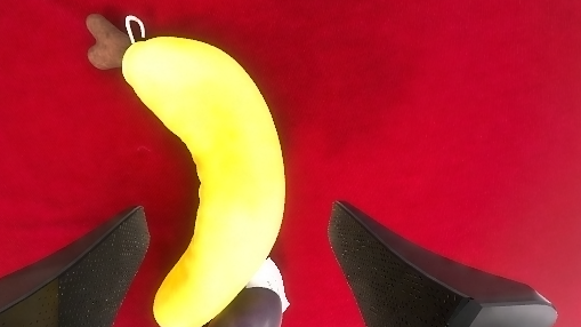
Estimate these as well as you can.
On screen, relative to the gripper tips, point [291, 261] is lower.
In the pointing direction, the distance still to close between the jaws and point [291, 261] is 4 centimetres.
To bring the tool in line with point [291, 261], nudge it right.
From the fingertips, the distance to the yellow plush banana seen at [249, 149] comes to 3 centimetres.
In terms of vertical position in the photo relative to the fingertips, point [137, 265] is further down.
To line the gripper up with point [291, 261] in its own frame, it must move 7 centimetres down.
